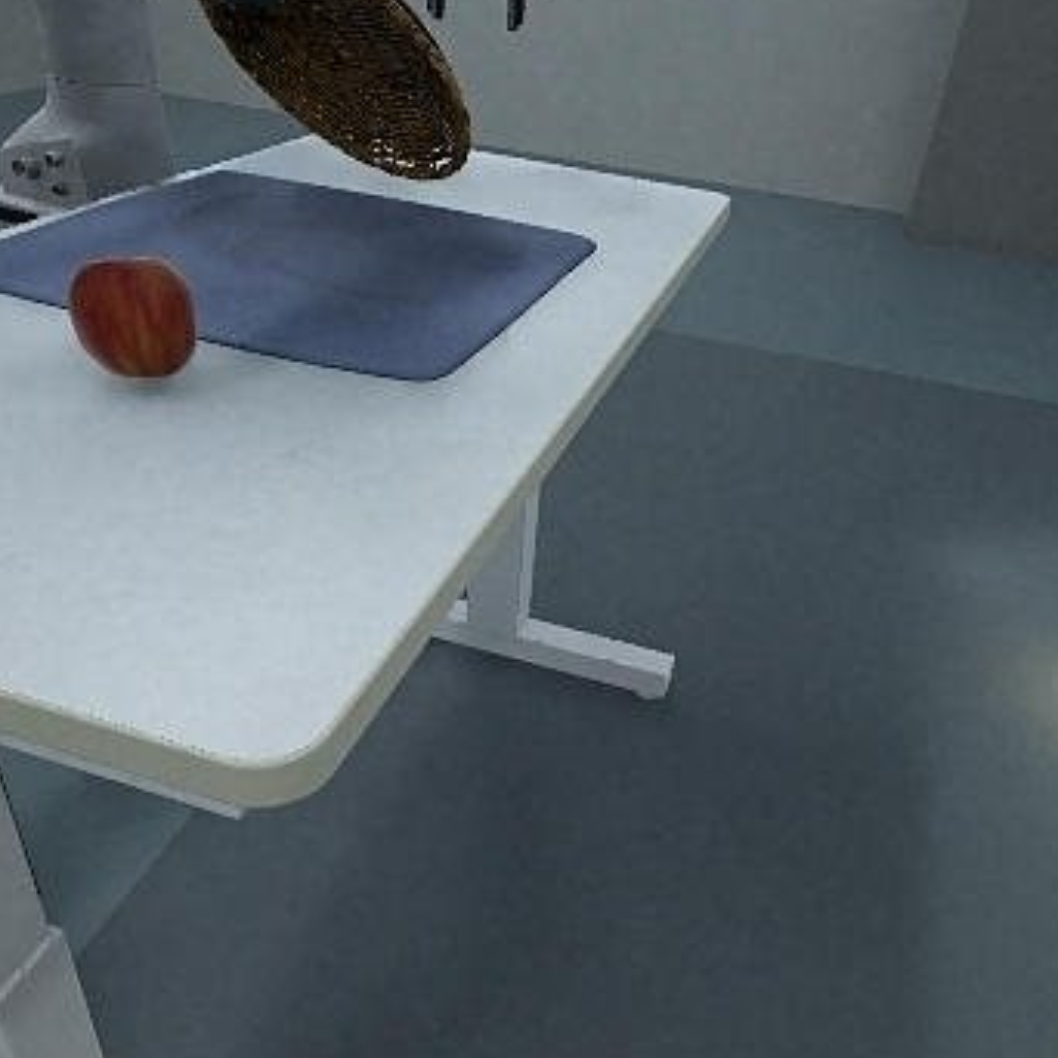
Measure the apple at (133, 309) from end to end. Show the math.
Actual span ~ 6.8 cm
Opposite edges: (133, 260), (133, 377)
Span in pixels = 377 - 260 = 117 px
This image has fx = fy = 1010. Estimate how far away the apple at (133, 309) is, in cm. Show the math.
Distance from the camera = focal length * actual span / span in pixels = 1010 * 6.8 / 117 = 58.7 cm
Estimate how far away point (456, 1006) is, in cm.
116.5
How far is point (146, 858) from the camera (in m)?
1.293
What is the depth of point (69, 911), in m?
1.218
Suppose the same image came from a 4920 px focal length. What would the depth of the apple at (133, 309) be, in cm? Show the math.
Distance from the camera = focal length * actual span / span in pixels = 4920 * 6.8 / 117 = 285.9 cm
